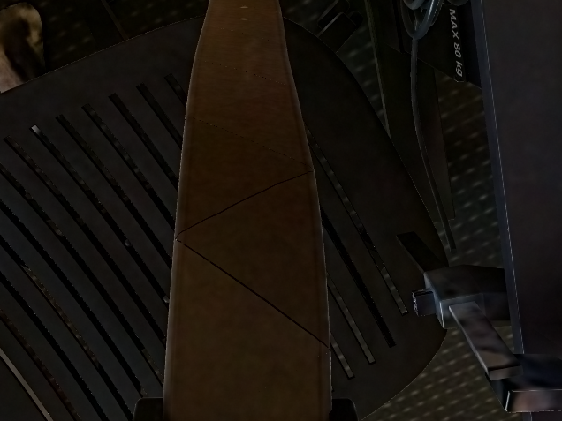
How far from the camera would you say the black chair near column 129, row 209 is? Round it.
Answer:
about 0.65 meters
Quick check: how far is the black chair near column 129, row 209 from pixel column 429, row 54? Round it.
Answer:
about 0.32 meters
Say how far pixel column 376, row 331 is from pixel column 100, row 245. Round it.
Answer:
about 0.28 meters
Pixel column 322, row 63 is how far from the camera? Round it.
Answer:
about 0.58 meters
